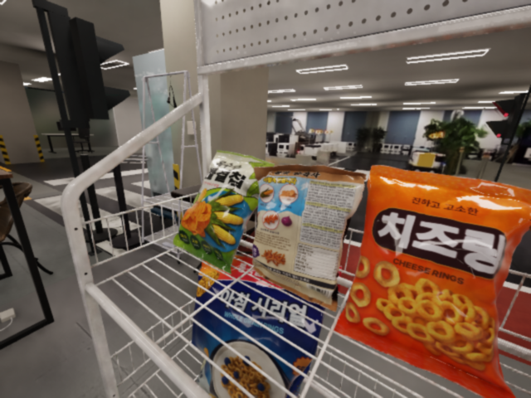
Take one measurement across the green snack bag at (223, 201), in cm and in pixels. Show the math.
True size ≈ 21.9 cm
Endpoints: (201, 258), (242, 154)
Size in the image = √((242 - 201)² + (258 - 154)²) = 112 px
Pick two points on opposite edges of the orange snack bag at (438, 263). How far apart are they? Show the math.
True size ≈ 21.8 cm
Endpoints: (423, 369), (451, 175)
Size in the image = √((451 - 423)² + (369 - 175)²) = 196 px
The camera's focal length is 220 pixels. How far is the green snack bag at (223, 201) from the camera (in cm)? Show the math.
Depth = focal length × true size / size in the image = 220 × 21.9 / 112 = 43.0 cm
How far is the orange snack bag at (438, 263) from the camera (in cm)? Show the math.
Depth = focal length × true size / size in the image = 220 × 21.8 / 196 = 24.5 cm
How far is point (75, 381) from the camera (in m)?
1.011
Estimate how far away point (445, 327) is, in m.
0.214
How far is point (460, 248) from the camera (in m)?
0.219
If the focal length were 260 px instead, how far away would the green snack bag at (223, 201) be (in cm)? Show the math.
Depth = focal length × true size / size in the image = 260 × 21.9 / 112 = 50.8 cm
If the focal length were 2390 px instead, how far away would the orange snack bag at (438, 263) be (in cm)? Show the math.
Depth = focal length × true size / size in the image = 2390 × 21.8 / 196 = 265.8 cm
